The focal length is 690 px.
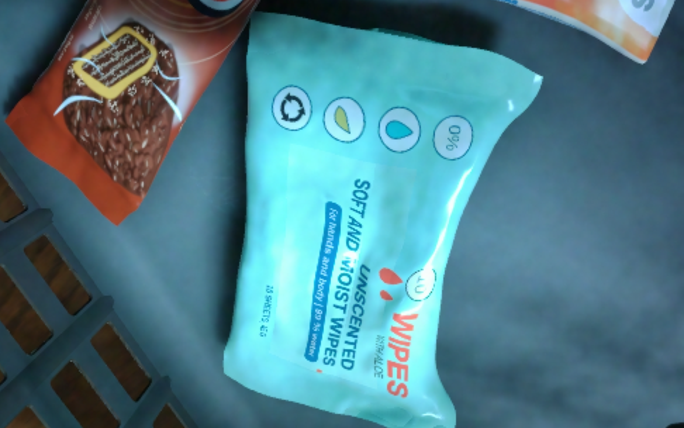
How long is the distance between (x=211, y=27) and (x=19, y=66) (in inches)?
3.09

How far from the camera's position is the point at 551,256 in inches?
9.04

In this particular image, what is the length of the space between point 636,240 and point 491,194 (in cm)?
4.9

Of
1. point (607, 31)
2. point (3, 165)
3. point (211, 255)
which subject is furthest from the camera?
point (211, 255)

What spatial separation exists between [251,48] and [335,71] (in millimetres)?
27

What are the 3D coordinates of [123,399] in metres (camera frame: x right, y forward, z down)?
(-0.072, 0.227, 0.061)

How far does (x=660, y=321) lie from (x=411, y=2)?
135mm

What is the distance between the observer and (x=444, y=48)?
187 mm

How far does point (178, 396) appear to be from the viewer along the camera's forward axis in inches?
9.88

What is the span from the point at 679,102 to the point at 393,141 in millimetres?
89

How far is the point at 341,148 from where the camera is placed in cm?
20.0

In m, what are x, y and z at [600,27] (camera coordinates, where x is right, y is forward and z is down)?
(0.067, 0.178, -0.048)

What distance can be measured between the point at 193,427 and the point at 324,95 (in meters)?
0.133

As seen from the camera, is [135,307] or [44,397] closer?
[44,397]

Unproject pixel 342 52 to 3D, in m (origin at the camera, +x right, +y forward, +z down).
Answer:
(0.000, 0.194, -0.045)

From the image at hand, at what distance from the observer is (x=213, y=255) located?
9.67 inches

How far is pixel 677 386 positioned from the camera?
24.0 centimetres

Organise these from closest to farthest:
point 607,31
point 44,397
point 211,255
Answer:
point 607,31 < point 44,397 < point 211,255

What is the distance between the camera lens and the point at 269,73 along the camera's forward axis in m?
0.200

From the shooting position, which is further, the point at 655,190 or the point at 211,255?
the point at 211,255

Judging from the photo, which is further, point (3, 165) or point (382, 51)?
point (3, 165)

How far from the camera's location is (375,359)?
211 mm

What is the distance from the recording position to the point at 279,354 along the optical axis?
0.227m
